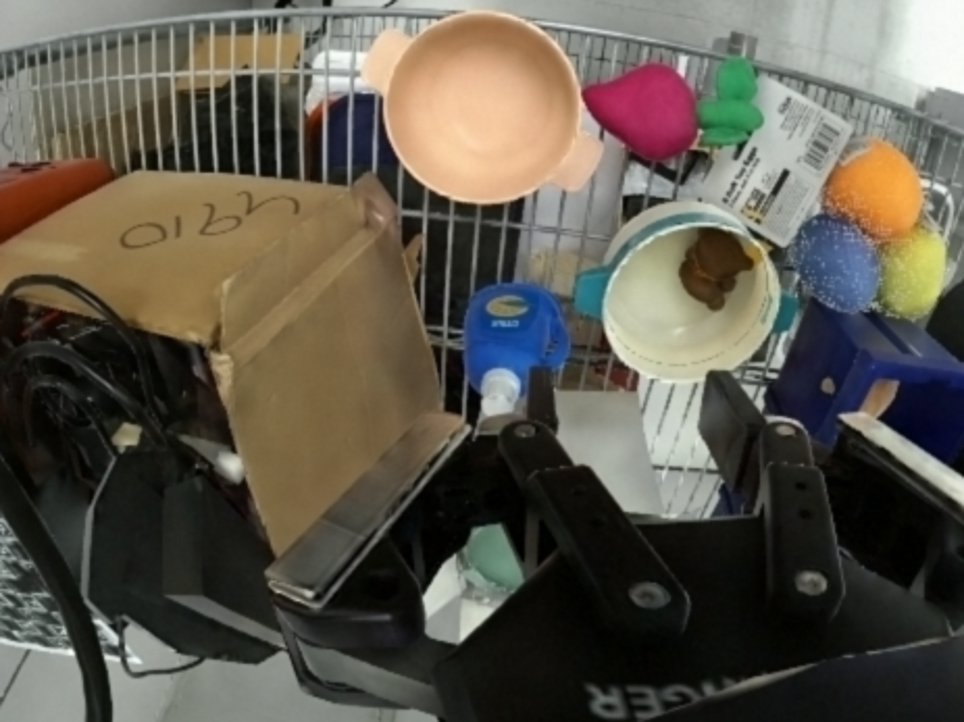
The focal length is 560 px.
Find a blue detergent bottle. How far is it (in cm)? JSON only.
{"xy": [509, 327], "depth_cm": 36.6}
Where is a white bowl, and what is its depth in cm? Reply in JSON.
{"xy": [646, 344], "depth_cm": 43.1}
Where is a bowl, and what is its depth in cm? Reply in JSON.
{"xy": [486, 138], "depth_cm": 37.1}
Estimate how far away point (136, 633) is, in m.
0.701
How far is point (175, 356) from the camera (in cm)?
25.6
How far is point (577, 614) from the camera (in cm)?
7.4
